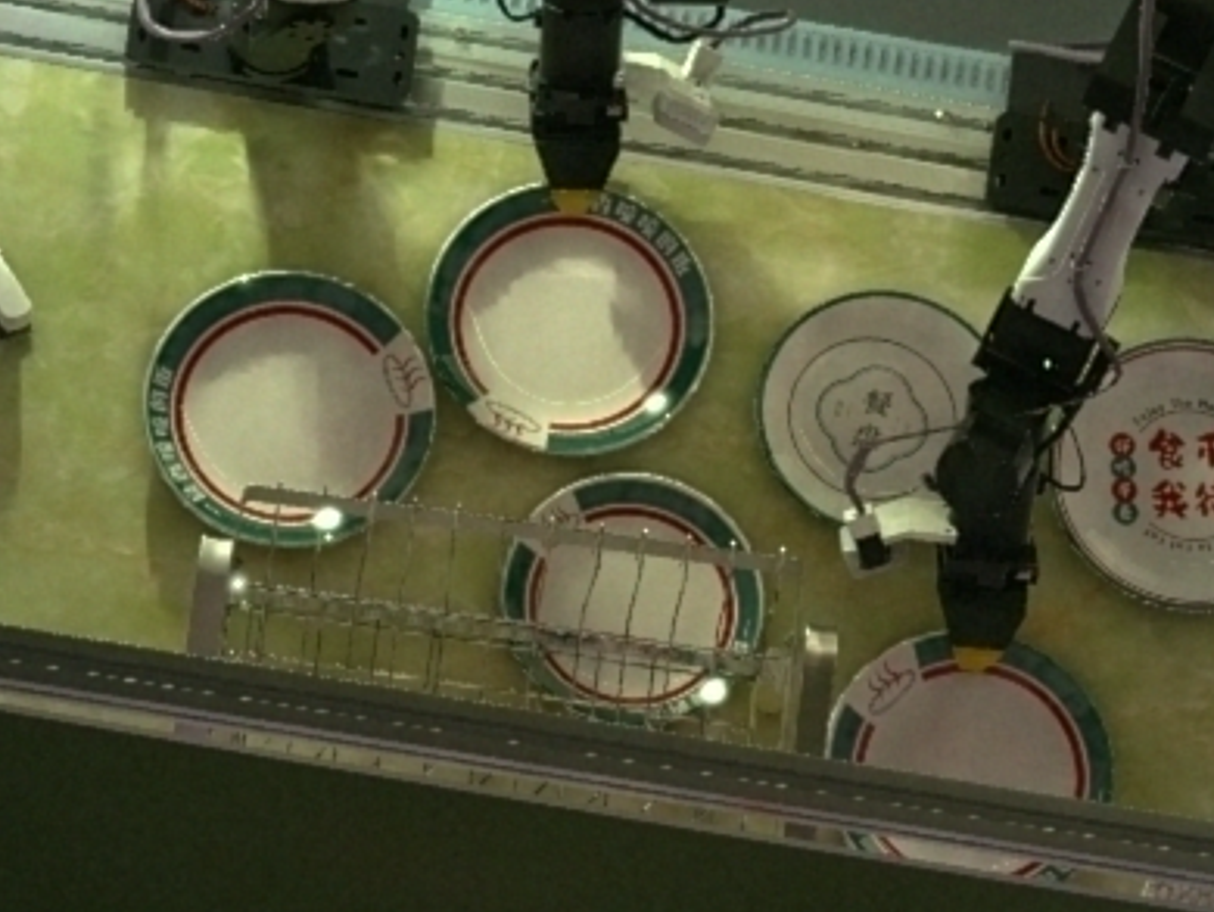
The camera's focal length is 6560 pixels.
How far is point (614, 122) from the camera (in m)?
4.511
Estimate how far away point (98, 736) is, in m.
3.420
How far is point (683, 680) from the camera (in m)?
4.485
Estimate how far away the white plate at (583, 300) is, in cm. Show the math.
Real span ~ 20.1 cm
Opposite edges: (423, 317), (712, 317)
Apparent span = 712 - 423 = 289 px
Depth = focal length * real span / apparent span = 6560 * 20.1 / 289 = 456.2 cm
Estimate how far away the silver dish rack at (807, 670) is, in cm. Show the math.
Real span ~ 40.2 cm
Opposite edges: (196, 557), (837, 658)
Apparent span = sqrt((837 - 196)**2 + (658 - 557)**2) = 649 px
Depth = focal length * real span / apparent span = 6560 * 40.2 / 649 = 406.3 cm
